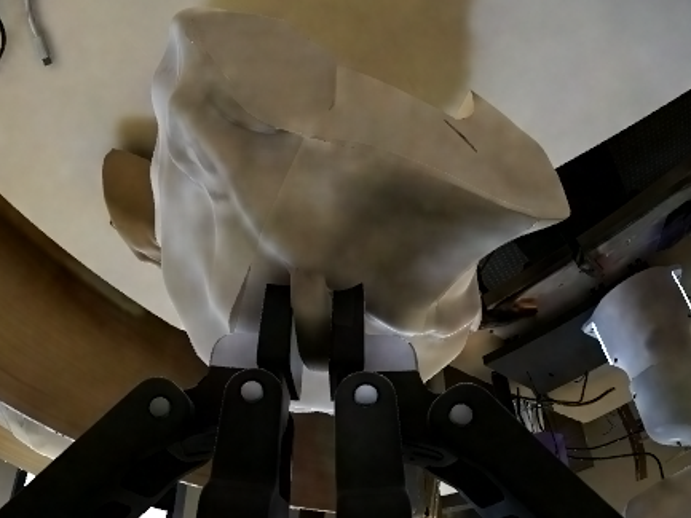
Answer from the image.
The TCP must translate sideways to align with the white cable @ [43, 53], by 9.0in to the left.
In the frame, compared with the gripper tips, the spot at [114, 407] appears lower.
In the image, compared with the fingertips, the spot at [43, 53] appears higher.
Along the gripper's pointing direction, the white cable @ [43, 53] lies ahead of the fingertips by 7.0in.
